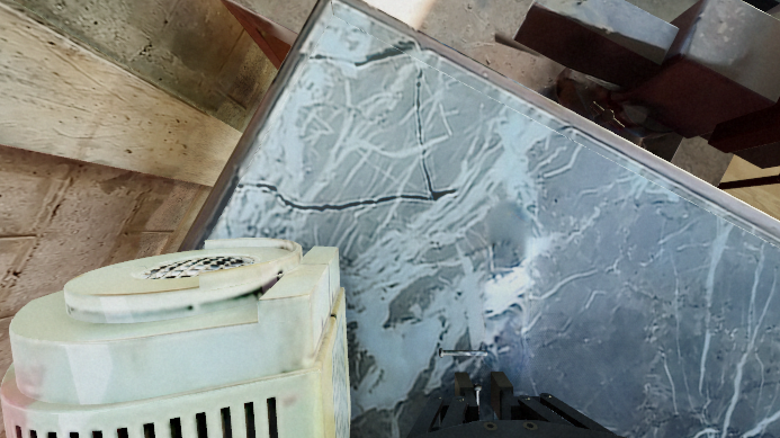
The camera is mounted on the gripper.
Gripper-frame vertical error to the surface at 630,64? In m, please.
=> Go 0.287 m up.
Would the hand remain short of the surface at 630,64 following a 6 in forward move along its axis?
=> yes
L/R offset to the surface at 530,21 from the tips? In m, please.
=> Should be 0.124 m right.
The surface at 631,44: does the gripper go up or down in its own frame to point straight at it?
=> The gripper should go up.
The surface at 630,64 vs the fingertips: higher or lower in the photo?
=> The surface at 630,64 is higher in the photo.
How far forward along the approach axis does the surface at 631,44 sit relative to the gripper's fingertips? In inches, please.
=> Still 8.3 in.
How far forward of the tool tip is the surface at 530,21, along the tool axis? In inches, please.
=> Estimated 9.6 in.
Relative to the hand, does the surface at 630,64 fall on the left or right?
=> Right, as far as I can tell.
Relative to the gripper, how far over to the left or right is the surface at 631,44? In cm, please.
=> It's 23.1 cm right.
